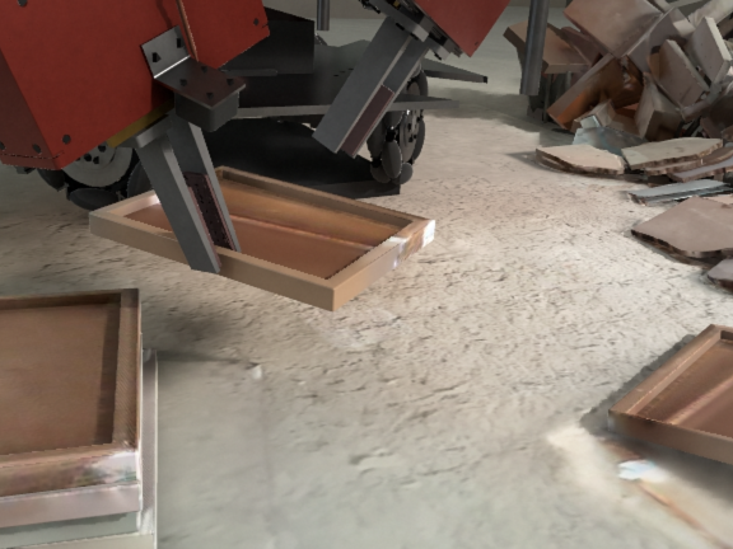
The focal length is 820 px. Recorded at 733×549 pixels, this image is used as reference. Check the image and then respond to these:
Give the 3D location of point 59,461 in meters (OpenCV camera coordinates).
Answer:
(-0.132, 0.081, 0.361)

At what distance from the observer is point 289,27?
872mm

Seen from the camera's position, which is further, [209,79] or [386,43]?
[386,43]

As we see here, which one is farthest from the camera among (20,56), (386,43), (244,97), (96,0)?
(244,97)

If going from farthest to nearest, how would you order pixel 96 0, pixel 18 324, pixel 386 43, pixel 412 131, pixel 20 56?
1. pixel 412 131
2. pixel 386 43
3. pixel 18 324
4. pixel 96 0
5. pixel 20 56

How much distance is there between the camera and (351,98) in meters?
0.55

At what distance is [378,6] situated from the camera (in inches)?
20.45

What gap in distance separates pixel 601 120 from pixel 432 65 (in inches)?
13.02

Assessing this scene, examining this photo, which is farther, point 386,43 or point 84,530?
point 386,43

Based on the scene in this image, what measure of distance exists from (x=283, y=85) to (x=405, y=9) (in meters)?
0.33

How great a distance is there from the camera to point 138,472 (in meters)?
0.37

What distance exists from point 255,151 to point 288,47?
0.17m

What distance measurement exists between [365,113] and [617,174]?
60.5 cm

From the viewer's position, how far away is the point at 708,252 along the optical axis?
781 mm

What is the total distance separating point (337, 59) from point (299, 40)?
14.0 cm

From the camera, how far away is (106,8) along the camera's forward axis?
381mm

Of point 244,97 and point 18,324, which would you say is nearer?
point 18,324

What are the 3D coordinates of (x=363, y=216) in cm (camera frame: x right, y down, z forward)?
(-0.2, -4.0, 57.0)

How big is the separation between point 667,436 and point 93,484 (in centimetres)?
32.2

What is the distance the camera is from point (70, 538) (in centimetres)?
38.0

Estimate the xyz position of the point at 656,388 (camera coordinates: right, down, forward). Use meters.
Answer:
(0.191, 0.075, 0.532)

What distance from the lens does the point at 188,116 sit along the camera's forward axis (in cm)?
41.4

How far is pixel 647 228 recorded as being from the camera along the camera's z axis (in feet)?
2.80
